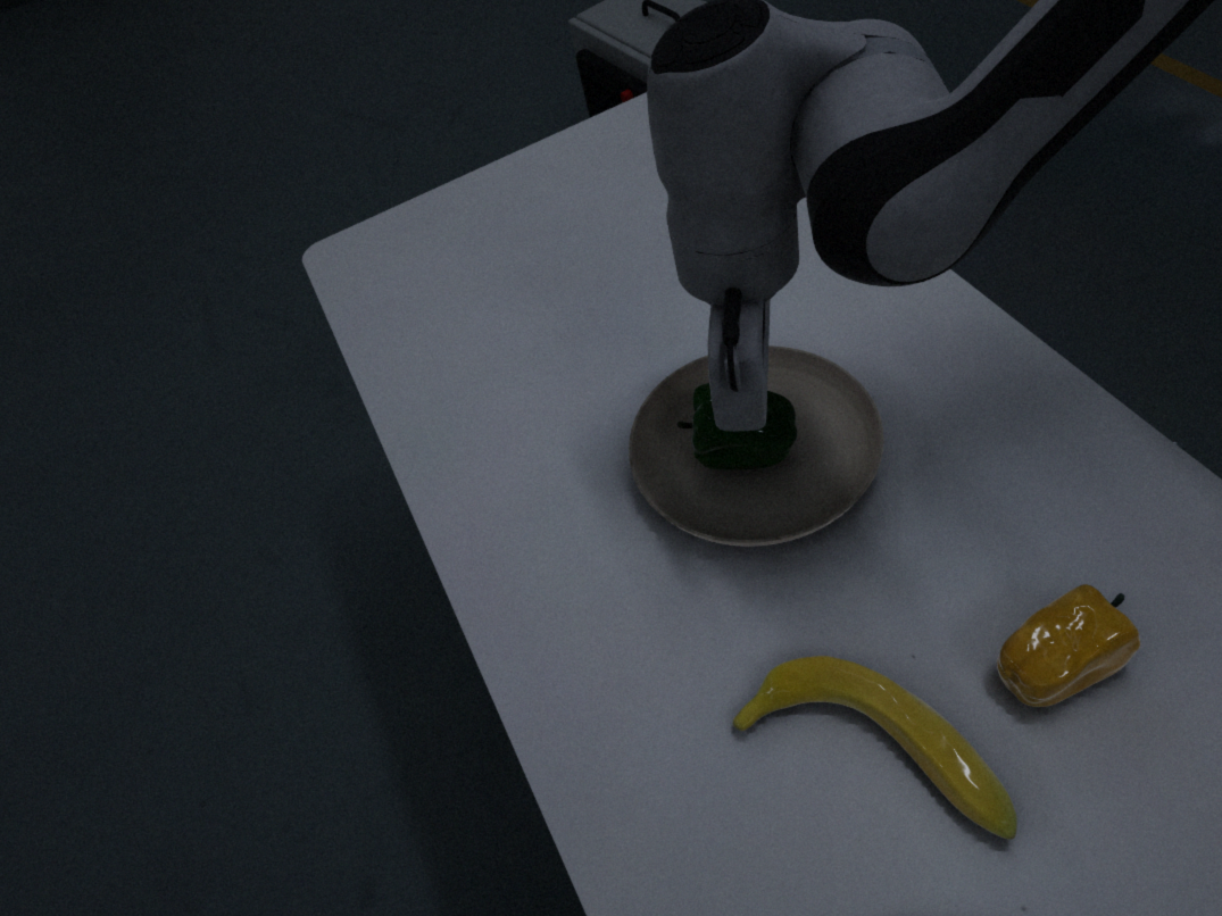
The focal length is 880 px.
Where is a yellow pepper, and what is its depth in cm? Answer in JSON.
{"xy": [1080, 617], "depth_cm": 60.7}
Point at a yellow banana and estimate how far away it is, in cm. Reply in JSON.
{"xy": [945, 751], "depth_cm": 59.0}
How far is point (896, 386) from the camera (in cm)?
83.0
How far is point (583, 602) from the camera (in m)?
0.750
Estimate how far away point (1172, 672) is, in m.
0.627
